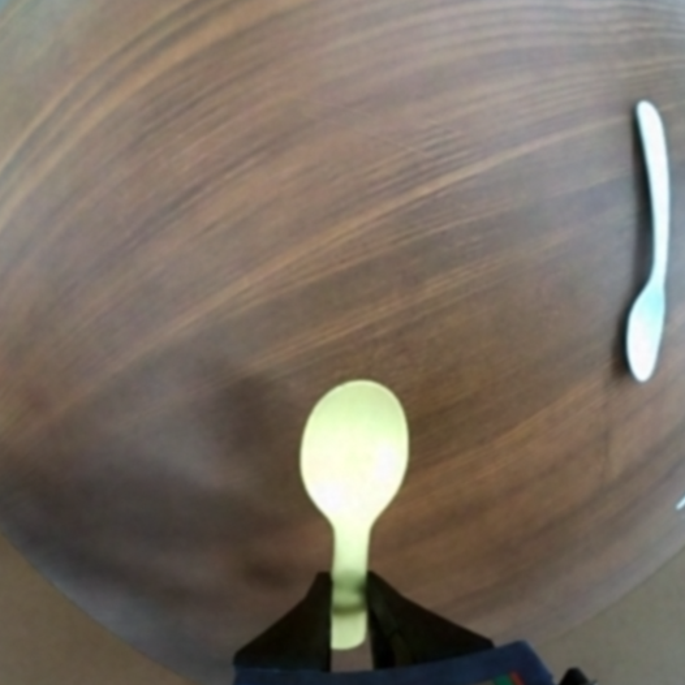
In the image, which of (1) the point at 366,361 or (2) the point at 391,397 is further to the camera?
(1) the point at 366,361

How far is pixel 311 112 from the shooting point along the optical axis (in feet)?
0.385

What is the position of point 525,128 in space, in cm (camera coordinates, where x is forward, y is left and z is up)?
(12.1, -8.3, 9.6)

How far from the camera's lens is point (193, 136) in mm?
117

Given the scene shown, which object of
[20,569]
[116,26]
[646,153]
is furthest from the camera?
[20,569]

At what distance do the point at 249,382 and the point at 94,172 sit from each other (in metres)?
0.123

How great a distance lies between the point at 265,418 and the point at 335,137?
4.89 inches

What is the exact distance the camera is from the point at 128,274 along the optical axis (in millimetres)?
131

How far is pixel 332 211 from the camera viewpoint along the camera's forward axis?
0.129 metres

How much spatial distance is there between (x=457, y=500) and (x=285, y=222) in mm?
165

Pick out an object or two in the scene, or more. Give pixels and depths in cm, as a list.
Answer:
- yellow spoon (344, 483): 10.9 cm
- white spoon (653, 313): 14.3 cm

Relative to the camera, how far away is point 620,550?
211mm

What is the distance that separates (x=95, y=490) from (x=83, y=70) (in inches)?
9.38

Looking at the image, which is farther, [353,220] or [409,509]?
[409,509]

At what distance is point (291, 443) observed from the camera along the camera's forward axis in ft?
0.512

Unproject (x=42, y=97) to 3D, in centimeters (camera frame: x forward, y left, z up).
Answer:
(9.9, 15.6, 13.1)

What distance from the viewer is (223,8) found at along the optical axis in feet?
0.322

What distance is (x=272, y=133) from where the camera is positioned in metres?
0.119
